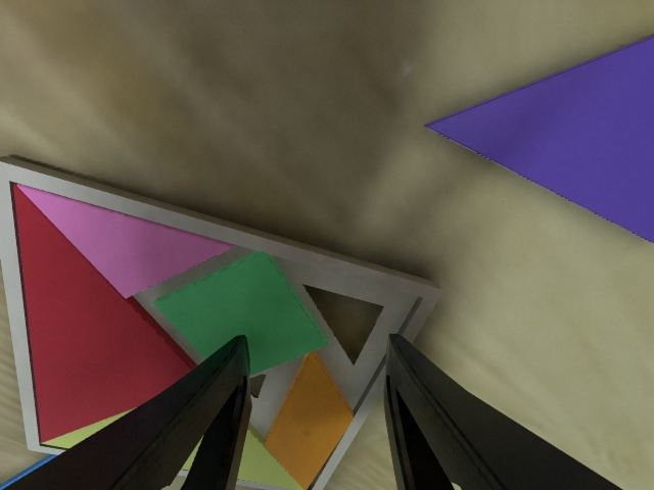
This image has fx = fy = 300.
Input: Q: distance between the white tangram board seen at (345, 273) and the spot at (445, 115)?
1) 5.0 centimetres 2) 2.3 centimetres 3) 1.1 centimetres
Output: 1
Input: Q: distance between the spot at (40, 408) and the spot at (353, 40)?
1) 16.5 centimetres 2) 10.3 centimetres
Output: 1
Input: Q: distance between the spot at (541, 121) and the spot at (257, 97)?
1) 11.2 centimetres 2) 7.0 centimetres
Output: 2
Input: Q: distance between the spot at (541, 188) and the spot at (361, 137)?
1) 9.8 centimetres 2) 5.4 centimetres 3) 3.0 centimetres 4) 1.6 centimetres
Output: 2
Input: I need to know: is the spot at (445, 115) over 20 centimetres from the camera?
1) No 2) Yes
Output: 1
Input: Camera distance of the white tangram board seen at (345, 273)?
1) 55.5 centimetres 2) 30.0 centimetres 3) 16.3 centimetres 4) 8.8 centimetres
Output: 4
